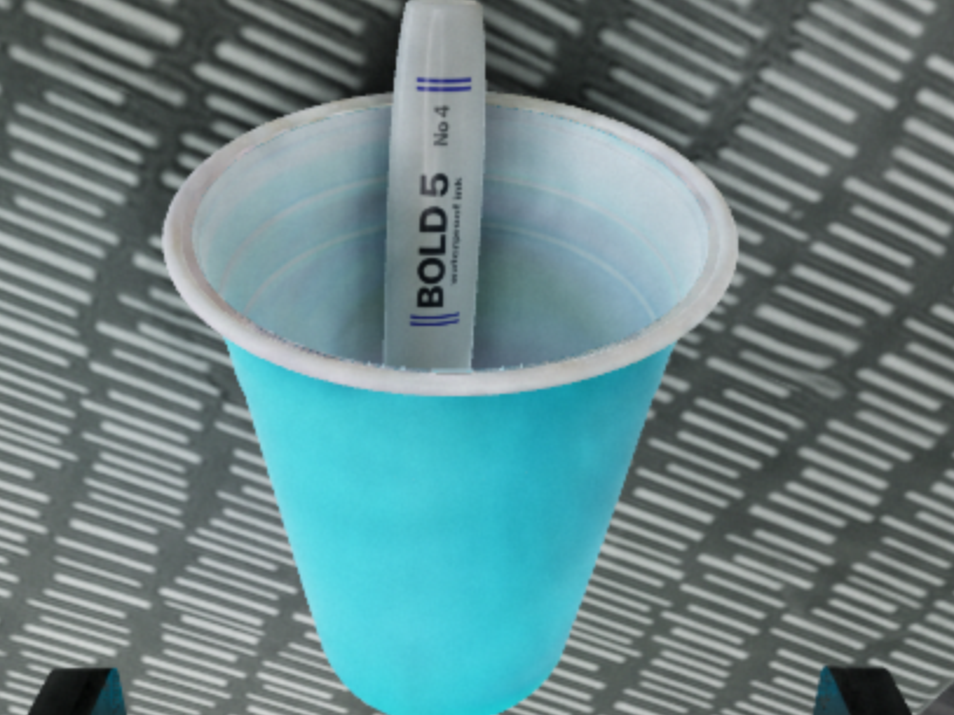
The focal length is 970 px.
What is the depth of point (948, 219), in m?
0.222
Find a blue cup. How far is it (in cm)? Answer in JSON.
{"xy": [409, 523], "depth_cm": 16.5}
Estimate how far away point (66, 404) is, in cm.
24.7
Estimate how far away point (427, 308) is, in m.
0.210
